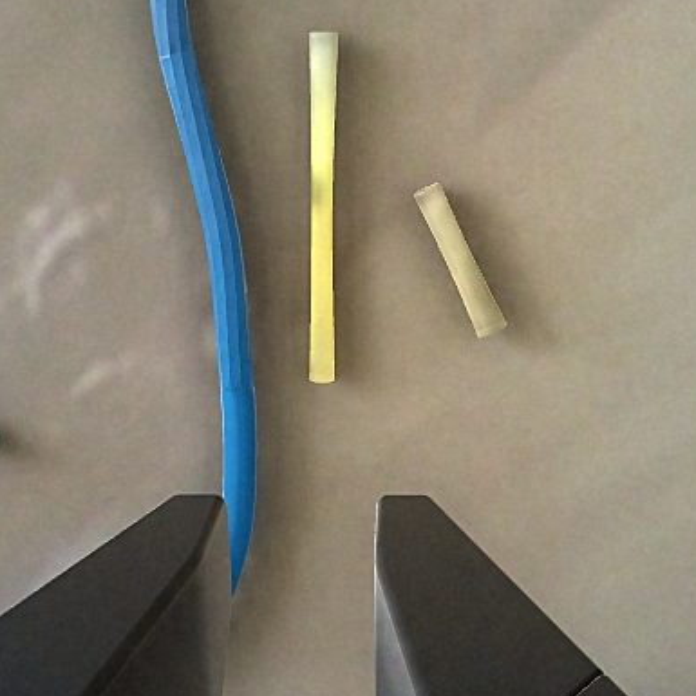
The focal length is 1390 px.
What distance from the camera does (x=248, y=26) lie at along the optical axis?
0.472 ft

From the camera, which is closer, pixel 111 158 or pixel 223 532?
pixel 223 532

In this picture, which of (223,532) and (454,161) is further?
(454,161)

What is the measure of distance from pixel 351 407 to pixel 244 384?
1.2 centimetres

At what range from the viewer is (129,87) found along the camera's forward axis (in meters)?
0.146

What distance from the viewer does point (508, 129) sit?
14.4 centimetres

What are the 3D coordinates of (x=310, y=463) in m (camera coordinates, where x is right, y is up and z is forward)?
(-0.004, -0.013, 0.153)

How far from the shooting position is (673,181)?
14.4cm

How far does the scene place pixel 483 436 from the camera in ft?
0.495

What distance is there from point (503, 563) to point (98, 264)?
55mm

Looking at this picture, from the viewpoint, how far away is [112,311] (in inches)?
5.94

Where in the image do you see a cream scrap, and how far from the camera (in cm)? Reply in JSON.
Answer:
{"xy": [431, 203], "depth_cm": 14.2}

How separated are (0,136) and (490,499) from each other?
0.065 m

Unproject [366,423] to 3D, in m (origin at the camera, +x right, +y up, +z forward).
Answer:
(0.002, -0.008, 0.151)

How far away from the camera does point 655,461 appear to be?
150 mm

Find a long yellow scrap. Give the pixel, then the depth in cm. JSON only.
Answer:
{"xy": [320, 300], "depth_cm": 14.6}

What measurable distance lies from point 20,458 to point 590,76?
0.243ft

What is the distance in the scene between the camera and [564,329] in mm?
148
